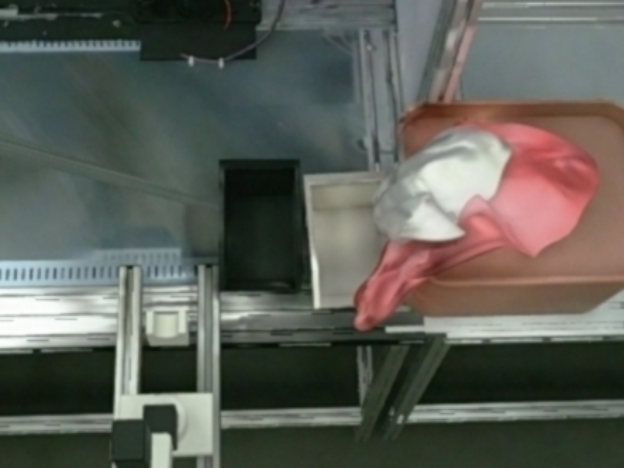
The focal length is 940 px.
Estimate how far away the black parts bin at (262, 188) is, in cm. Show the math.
Physical span ≈ 18.5 cm
Opposite edges: (260, 159), (260, 291)
Span in the image = 291 - 159 = 132 px
Distance from the camera = focal length · physical span / span in the image = 940 · 18.5 / 132 = 131.7 cm
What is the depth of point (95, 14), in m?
1.478
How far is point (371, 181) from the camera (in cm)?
129.9
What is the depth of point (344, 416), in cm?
187.1
